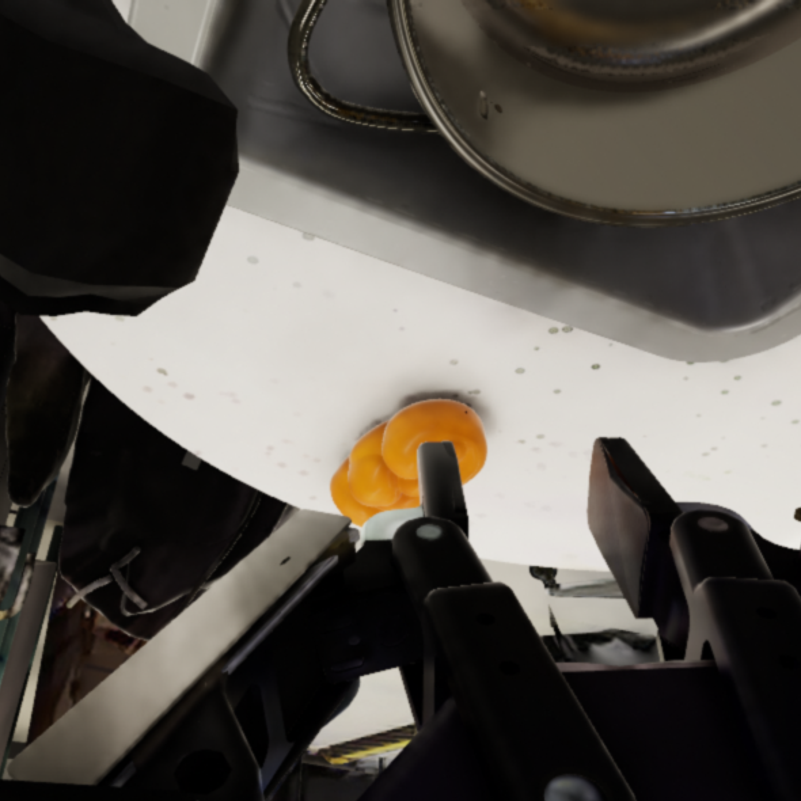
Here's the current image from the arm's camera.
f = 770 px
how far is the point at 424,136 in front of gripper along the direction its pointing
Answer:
I'd say 5.9cm.
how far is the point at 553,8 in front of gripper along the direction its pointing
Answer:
I'd say 8.3cm.
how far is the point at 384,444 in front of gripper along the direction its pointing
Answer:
I'd say 7.2cm.
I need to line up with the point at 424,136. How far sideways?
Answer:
About 2.0cm to the left, I think.
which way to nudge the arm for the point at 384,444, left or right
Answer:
From what I can see, left.
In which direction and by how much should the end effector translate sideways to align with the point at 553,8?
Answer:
Just about 1.6cm to the right.
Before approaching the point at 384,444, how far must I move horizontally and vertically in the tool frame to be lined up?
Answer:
It's 2.9cm to the left and 2.7cm down in the gripper's frame.
